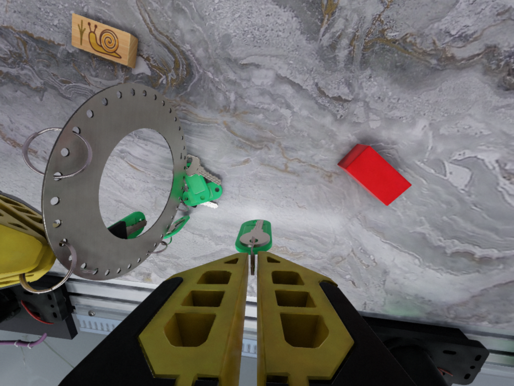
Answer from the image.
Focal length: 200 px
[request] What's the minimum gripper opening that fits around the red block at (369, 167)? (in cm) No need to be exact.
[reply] 4
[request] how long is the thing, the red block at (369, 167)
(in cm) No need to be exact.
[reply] 7
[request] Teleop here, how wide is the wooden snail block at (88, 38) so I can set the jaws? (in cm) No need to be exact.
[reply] 3
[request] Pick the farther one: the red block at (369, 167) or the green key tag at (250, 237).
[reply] red block
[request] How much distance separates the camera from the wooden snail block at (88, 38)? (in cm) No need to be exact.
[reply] 20
